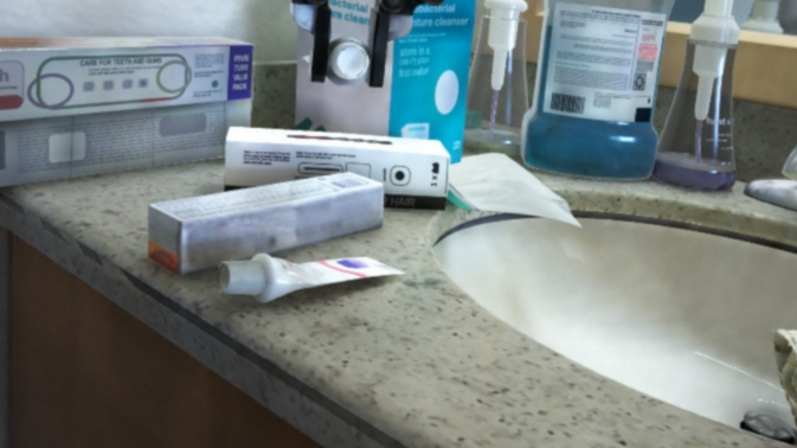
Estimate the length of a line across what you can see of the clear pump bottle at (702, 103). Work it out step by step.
True span ≈ 13.3 cm
Endpoints: (692, 189), (710, 41)
Span in the image = √((710 - 692)² + (189 - 41)²) = 149 px
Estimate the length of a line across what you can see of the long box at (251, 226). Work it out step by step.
True span ≈ 14.5 cm
Endpoints: (148, 243), (383, 205)
Span in the image = √((383 - 148)² + (243 - 205)²) = 238 px
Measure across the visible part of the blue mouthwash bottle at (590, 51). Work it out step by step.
True span ≈ 11.1 cm
Endpoints: (540, 45), (661, 60)
Span in the image = √((661 - 540)² + (60 - 45)²) = 122 px
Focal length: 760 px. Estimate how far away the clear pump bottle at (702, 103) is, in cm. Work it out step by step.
Distance from the camera = focal length · true span / span in the image = 760 · 13.3 / 149 = 67.8 cm
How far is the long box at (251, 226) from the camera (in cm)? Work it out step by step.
Distance from the camera = focal length · true span / span in the image = 760 · 14.5 / 238 = 46.3 cm
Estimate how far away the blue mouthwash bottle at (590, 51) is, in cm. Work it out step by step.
Distance from the camera = focal length · true span / span in the image = 760 · 11.1 / 122 = 69.1 cm
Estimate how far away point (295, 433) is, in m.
0.36
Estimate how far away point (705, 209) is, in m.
0.64
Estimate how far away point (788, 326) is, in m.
0.64
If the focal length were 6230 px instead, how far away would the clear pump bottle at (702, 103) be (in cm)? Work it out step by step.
Distance from the camera = focal length · true span / span in the image = 6230 · 13.3 / 149 = 556.1 cm
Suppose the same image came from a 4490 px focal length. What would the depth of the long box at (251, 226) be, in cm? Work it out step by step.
Distance from the camera = focal length · true span / span in the image = 4490 · 14.5 / 238 = 273.6 cm
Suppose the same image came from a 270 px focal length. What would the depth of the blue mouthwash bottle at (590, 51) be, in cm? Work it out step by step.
Distance from the camera = focal length · true span / span in the image = 270 · 11.1 / 122 = 24.6 cm
